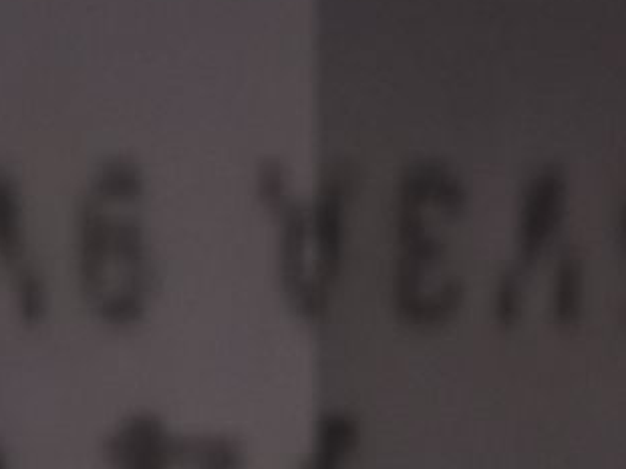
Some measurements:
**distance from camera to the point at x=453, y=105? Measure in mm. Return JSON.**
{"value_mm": 60}

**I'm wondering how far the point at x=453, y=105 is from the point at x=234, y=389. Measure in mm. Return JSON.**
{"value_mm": 15}

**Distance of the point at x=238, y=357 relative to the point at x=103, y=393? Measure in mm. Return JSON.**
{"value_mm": 6}

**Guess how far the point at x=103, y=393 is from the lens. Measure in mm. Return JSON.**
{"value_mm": 63}

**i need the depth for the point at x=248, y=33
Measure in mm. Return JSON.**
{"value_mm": 59}

